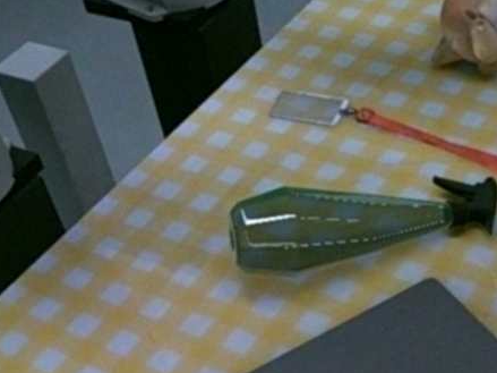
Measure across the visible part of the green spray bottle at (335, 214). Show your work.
Physical span ≈ 7.8 cm
Edges: (328, 189), (350, 260)
Span in the image = √((350 − 328)² + (260 − 189)²) = 74 px
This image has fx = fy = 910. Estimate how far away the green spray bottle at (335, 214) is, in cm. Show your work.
Distance = focal length × physical span / span in the image = 910 × 7.8 / 74 = 95.9 cm
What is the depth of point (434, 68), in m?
1.211
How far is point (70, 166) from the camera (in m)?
1.364
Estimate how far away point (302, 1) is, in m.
2.796
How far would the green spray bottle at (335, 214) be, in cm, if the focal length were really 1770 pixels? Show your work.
Distance = focal length × physical span / span in the image = 1770 × 7.8 / 74 = 186.6 cm
